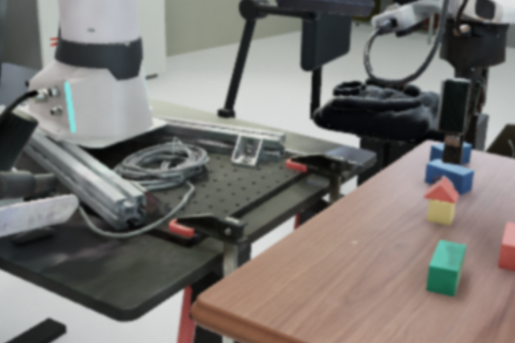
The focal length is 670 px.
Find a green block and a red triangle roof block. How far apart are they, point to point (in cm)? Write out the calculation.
Green block: pixel (444, 268), depth ≈ 64.6 cm
Red triangle roof block: pixel (442, 194), depth ≈ 79.6 cm
Difference across the image ≈ 6.5 cm
Depth difference = 79.6 - 64.6 = 15.0 cm
Distance = √(difference across the image² + depth difference²) = √(6.5² + 15.0²) = 16.3 cm
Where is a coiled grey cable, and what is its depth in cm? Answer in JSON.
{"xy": [125, 168], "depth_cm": 96.4}
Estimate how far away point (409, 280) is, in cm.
67.8
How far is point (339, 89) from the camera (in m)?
2.168
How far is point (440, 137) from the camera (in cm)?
201.4
